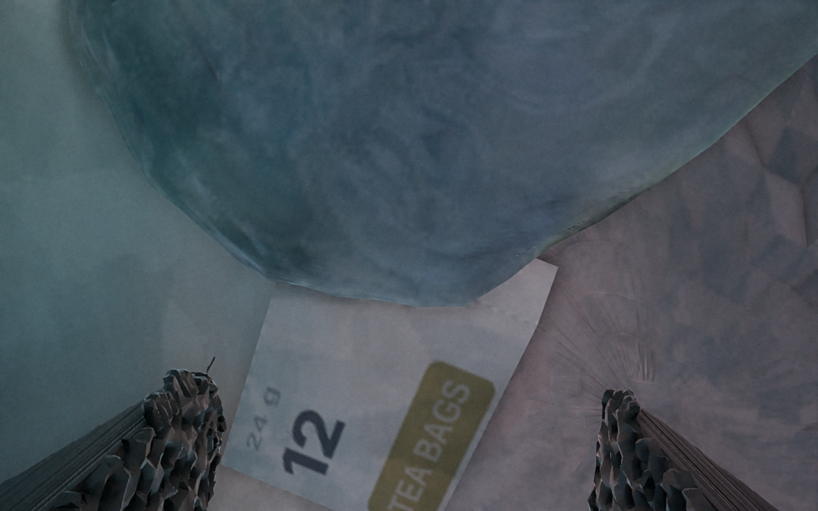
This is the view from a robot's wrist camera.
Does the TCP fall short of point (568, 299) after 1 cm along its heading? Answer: yes
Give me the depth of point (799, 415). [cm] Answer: around 12.0 cm
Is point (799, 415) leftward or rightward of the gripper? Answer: right
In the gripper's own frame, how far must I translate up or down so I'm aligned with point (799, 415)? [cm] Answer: 1.4 cm down
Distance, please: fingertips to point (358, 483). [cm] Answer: around 3.3 cm
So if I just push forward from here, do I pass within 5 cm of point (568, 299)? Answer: yes
